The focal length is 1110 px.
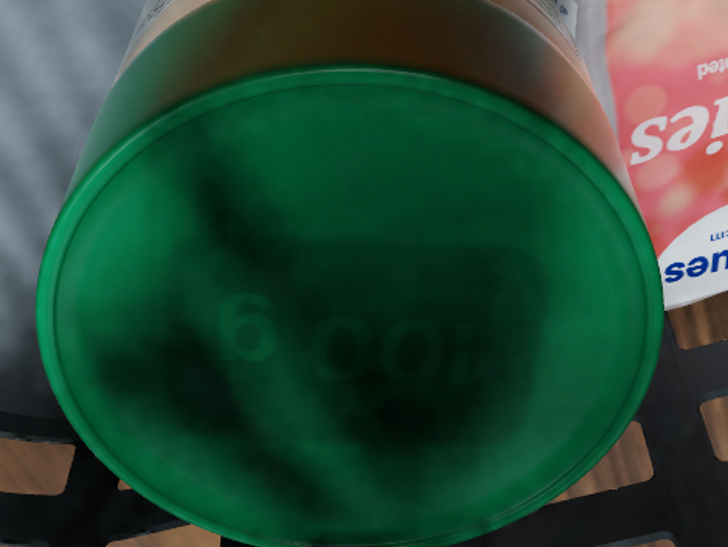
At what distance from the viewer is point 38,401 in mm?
220

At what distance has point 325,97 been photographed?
103 mm

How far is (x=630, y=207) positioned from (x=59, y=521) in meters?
0.131

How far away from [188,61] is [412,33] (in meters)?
0.022

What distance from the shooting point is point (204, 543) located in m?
0.302

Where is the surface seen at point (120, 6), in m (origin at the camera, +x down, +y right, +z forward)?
(-0.044, -0.041, 0.187)

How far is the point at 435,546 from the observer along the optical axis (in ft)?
0.452

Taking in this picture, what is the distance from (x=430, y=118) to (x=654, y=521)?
87 millimetres

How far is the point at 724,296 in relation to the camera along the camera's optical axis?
0.254 meters

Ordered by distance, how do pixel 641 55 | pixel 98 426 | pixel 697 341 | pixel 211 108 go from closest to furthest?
pixel 211 108, pixel 98 426, pixel 641 55, pixel 697 341

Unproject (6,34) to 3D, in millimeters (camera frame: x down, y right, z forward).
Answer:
(-40, -60, 190)

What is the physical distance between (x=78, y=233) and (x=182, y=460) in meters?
0.032

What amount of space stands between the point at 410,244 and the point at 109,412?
1.57 inches

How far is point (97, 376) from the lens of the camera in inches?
4.82

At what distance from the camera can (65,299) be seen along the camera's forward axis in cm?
11.6

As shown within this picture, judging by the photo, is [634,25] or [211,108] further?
[634,25]

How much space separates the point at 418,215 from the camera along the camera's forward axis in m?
0.110

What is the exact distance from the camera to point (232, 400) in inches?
4.90

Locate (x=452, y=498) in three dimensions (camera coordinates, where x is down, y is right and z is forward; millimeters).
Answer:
(27, 11, 134)

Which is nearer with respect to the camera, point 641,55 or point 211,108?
point 211,108

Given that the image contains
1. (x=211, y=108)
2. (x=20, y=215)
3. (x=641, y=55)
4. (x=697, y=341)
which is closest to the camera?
(x=211, y=108)

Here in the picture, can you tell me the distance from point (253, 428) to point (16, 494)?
3.70 inches

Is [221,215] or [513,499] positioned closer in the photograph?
[221,215]
